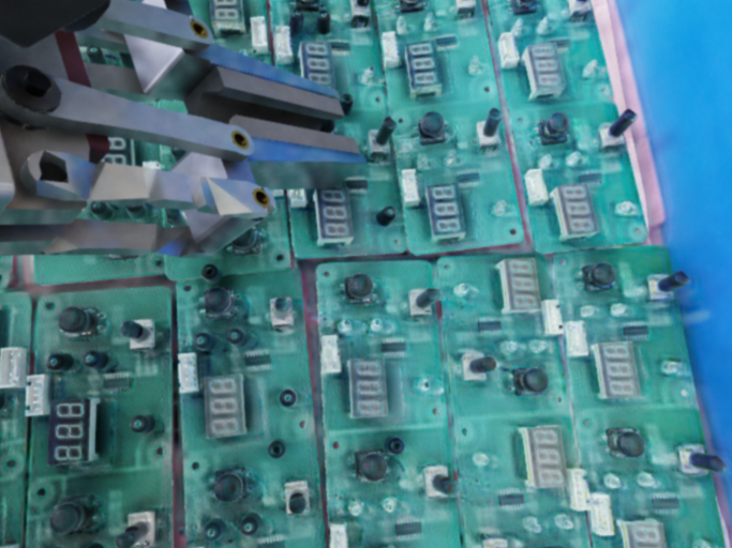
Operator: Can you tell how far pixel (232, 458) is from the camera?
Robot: About 21.2cm.
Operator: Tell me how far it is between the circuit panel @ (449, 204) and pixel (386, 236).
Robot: About 3.1cm.
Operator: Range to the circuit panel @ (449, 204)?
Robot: About 23.2cm.
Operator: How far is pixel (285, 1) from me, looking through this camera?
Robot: About 25.6cm.
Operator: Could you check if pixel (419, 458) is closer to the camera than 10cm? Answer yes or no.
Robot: No.
